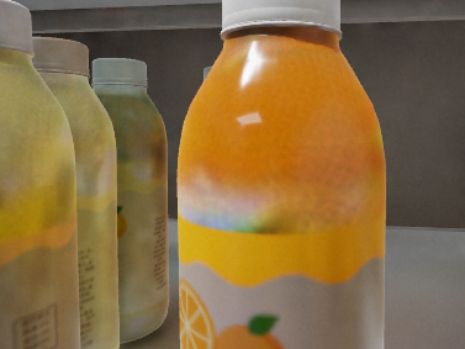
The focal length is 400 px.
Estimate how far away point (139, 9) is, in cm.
64.0
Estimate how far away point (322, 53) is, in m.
0.12
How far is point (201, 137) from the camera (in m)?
0.11
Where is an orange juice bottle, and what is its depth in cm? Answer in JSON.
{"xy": [275, 169], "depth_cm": 10.1}
